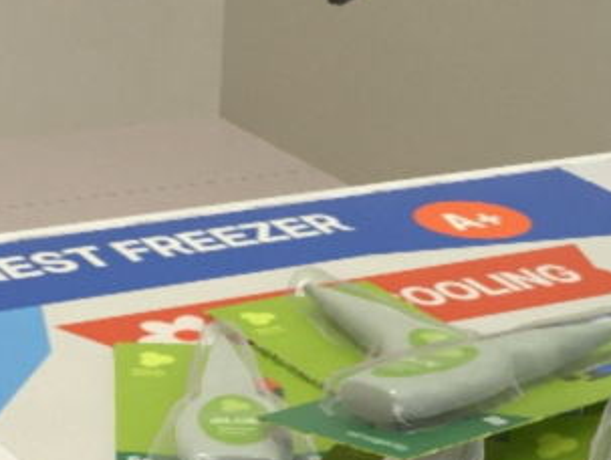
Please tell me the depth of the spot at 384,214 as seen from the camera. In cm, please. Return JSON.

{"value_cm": 75.5}

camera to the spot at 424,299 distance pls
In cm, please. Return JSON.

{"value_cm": 67.4}

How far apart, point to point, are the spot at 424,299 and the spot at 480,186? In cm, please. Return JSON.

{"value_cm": 12.9}

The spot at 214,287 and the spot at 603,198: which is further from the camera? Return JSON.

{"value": "spot at 603,198"}

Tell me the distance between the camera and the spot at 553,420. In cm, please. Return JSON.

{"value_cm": 52.8}

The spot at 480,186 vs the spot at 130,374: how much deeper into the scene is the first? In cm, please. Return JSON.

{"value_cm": 19.8}

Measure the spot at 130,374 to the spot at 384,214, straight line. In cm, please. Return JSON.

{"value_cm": 18.2}

